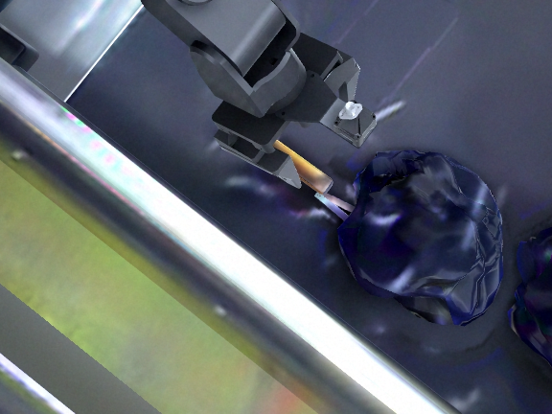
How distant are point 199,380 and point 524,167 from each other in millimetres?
358

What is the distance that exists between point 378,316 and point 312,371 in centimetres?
15.8

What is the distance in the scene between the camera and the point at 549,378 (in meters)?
2.23

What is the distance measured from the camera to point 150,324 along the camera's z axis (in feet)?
6.90

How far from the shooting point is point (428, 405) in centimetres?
210.5

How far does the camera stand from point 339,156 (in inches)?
88.94

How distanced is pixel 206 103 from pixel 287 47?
0.21 meters

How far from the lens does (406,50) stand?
226.5cm

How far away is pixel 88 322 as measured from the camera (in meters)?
2.12

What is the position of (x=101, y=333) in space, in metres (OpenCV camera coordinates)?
(-0.142, 0.102, 2.118)

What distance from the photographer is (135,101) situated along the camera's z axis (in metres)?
2.27

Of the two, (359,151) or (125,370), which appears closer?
(125,370)

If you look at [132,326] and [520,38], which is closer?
[132,326]

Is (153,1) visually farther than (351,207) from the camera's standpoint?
No

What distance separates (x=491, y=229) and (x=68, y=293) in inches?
14.67

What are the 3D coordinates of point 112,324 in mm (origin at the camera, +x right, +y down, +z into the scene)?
(-132, 95, 2114)

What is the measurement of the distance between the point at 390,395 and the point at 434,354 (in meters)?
0.14

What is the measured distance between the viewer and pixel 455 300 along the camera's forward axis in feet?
7.30

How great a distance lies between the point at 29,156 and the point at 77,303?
126mm

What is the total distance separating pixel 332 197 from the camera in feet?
7.38

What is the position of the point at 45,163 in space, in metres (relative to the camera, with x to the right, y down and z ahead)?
(-0.188, -0.036, 2.131)
